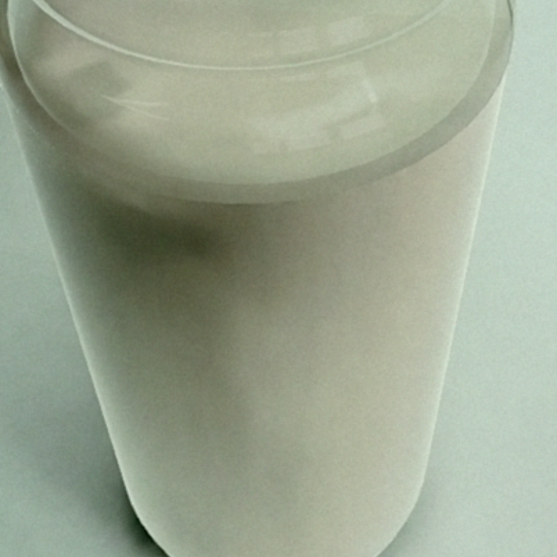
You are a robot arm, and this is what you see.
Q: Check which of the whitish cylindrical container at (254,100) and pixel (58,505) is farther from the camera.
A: pixel (58,505)
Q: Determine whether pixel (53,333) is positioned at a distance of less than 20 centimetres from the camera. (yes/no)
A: no
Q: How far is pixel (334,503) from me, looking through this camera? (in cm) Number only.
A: 18.9
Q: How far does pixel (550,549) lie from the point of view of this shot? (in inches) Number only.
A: 9.2
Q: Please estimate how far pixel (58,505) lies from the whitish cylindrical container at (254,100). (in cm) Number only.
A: 15.7
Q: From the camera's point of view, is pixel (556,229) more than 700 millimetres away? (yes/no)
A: no
